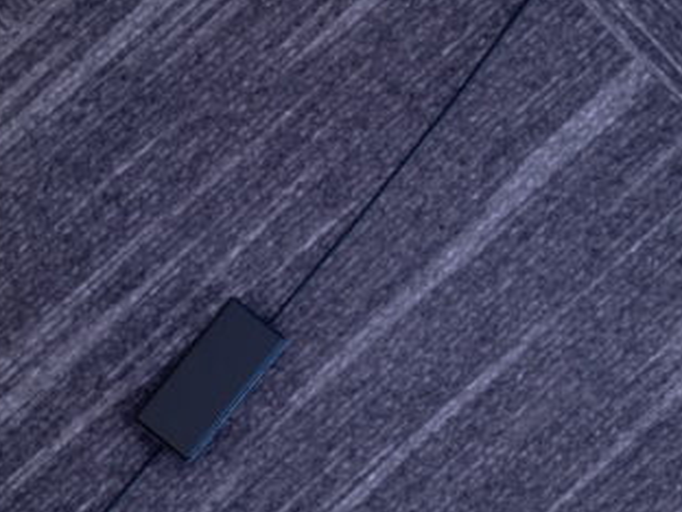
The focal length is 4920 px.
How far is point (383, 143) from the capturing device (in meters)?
3.60

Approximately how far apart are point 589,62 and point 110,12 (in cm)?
35.3

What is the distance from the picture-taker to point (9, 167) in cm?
358.9

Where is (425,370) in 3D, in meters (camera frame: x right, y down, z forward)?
(0.061, 0.083, 3.579)

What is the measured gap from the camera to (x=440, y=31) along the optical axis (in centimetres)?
361.4

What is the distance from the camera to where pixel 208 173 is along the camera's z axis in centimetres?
359.3

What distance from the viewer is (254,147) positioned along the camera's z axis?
3.60 m

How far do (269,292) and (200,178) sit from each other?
0.321 feet

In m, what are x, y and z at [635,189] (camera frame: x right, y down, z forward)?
(0.215, -0.049, 3.603)

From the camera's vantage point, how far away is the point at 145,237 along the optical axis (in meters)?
3.58

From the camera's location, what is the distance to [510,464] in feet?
11.72

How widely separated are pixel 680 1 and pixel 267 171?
33.0 cm

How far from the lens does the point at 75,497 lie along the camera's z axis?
355.7 centimetres

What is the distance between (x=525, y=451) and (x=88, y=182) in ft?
1.23

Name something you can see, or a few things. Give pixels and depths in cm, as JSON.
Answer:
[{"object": "power supply", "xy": [180, 432], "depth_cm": 353.4}]
